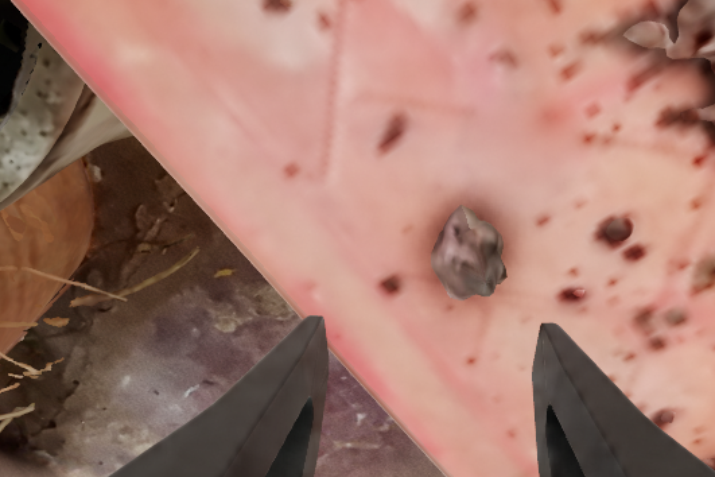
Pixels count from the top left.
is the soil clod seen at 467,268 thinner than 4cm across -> Yes.
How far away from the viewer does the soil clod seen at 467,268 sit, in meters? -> 0.136m.
